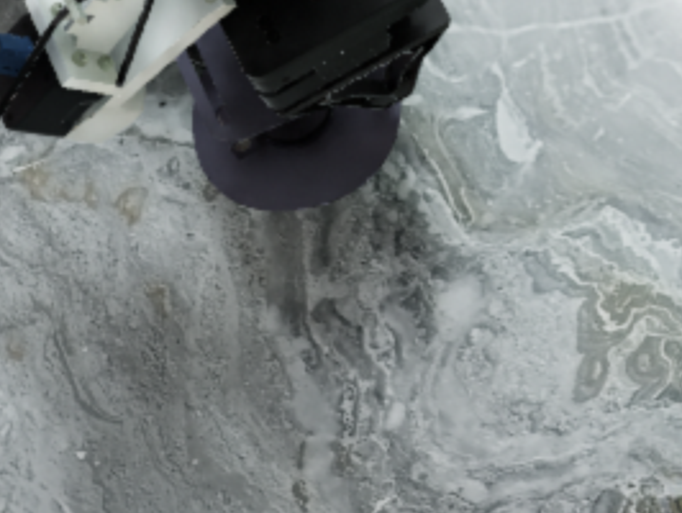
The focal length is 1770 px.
Input: How much is the distance from the point at 291,306 to the point at 485,180 (metres)?
Output: Approximately 0.087m
Input: How far away from the viewer does the point at 291,306 sit (metres)?
Output: Approximately 0.671m
Input: What's the 3D distance the point at 75,373 to the point at 411,447 (metres)?
Output: Approximately 0.137m
Input: Is the point at 421,344 more than 0.29m from where the picture was taken?
Output: Yep
Input: Distance of the point at 421,344 relative to the point at 673,419 (metres)?
Output: Approximately 0.094m
Input: how far away is the point at 673,419 from the camera in this shot
(Unit: metres)
Output: Approximately 0.624m
Input: Distance of the point at 98,321 from camera < 0.4m?
Output: Nope
Input: Under 0.4m from the camera, the point at 411,447?
Output: Nope
